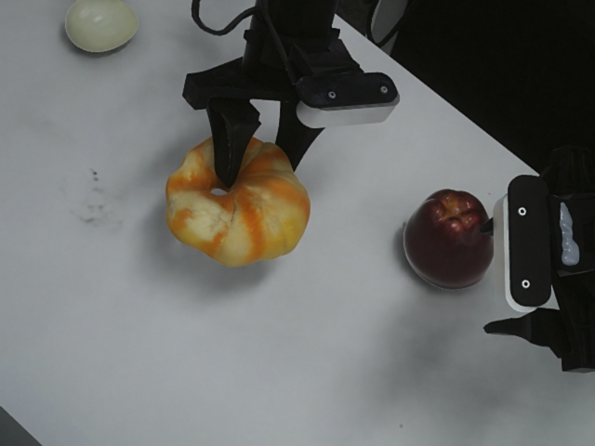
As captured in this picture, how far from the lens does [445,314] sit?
1.276m

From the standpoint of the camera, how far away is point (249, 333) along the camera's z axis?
124.4 cm

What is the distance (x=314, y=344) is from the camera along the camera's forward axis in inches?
49.09

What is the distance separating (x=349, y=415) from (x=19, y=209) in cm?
31.4

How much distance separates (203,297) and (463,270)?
8.21 inches

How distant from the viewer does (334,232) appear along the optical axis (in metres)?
1.298

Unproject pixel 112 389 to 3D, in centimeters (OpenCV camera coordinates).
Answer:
(-14.2, 12.8, 120.5)

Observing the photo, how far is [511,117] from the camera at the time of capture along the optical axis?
1.674m

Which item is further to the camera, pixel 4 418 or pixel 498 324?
pixel 498 324

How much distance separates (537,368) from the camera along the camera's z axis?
1264 millimetres

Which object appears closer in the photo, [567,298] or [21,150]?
[567,298]

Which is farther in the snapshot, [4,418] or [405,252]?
[405,252]

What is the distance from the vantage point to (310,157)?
52.35 inches

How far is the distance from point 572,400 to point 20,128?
0.503 metres

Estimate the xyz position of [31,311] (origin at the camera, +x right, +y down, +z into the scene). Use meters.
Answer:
(-0.208, 0.069, 1.227)

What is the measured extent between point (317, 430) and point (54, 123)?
0.342 metres

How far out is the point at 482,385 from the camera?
1.250 m
